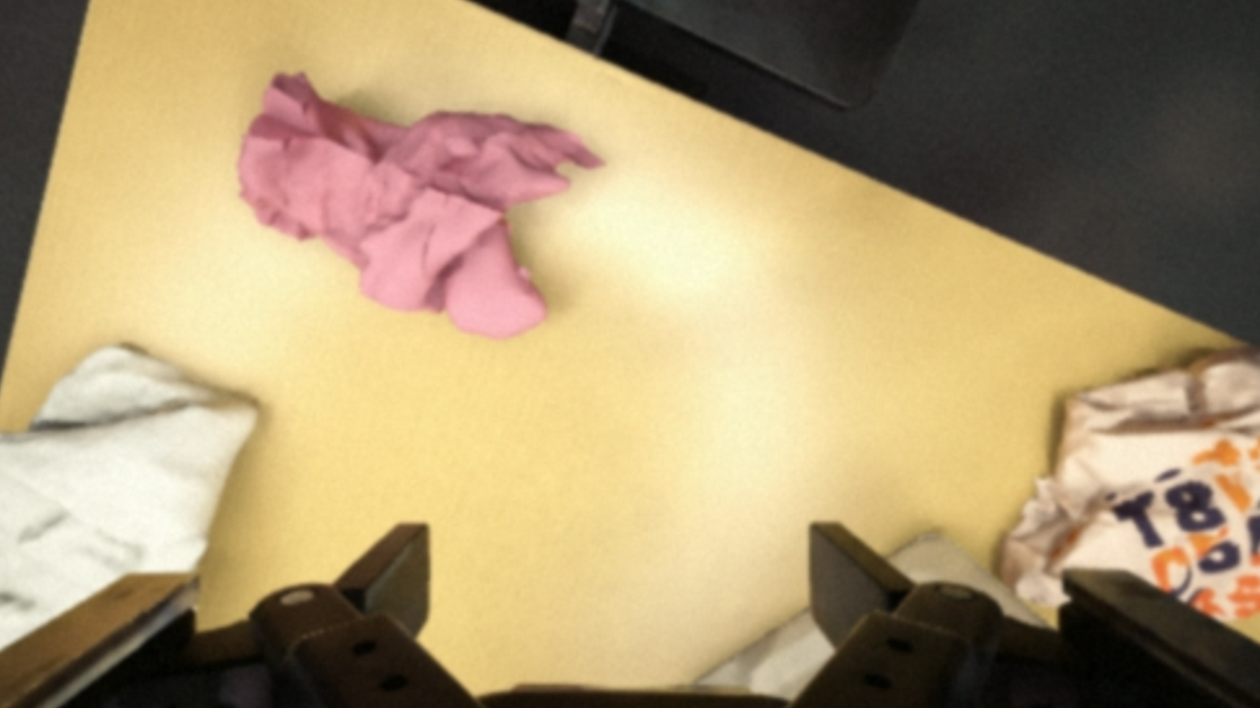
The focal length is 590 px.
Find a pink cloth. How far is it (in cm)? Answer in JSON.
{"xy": [322, 175], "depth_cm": 31.7}
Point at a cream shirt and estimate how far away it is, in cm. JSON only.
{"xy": [1188, 507], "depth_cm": 39.0}
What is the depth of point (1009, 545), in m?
0.44
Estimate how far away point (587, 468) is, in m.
0.42
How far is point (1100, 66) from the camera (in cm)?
112.3
